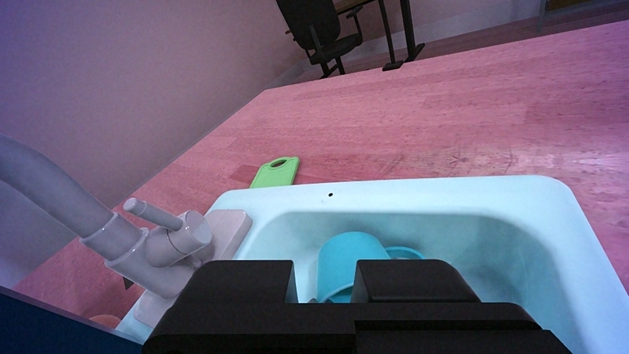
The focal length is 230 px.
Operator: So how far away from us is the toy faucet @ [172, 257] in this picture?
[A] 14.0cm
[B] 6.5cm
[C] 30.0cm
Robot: A
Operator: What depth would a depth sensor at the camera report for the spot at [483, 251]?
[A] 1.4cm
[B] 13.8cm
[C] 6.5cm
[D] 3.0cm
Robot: B
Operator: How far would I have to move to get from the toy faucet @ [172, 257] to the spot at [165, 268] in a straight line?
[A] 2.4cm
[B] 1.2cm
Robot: B
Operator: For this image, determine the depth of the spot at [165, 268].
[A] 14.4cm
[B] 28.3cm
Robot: A
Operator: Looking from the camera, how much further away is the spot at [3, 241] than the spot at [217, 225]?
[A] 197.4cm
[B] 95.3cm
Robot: B
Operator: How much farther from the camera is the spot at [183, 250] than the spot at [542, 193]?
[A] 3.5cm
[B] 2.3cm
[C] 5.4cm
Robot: B
